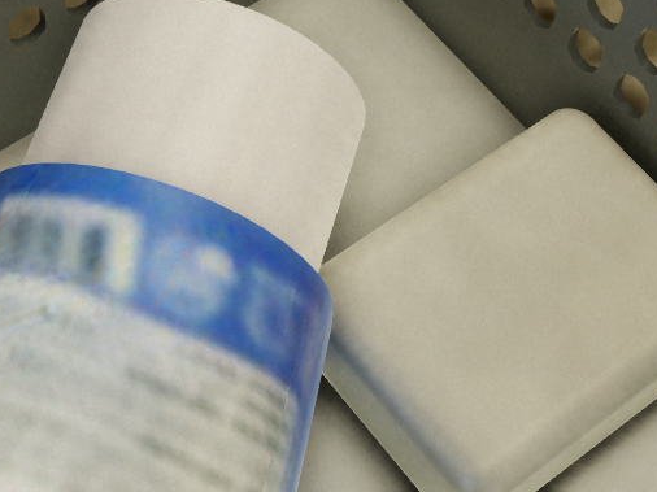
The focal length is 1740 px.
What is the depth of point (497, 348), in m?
0.202
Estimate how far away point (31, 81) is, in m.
0.226
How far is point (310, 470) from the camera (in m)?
0.209
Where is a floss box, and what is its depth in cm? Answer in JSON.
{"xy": [583, 322], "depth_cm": 20.4}
